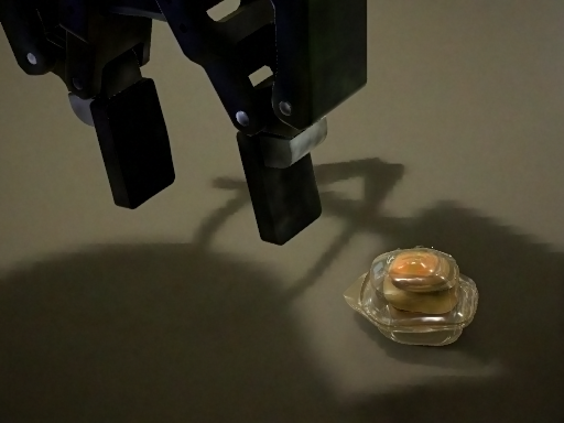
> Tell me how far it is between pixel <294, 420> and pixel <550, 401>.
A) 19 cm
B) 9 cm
B)
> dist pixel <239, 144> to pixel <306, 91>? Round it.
4 cm
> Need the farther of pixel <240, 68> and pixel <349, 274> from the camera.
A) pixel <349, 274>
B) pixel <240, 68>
A)
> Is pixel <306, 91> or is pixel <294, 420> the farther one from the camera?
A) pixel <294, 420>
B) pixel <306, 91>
A)
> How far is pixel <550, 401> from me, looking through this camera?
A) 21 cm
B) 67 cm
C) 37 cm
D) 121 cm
B)
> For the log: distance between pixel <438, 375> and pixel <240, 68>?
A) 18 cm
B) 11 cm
A)
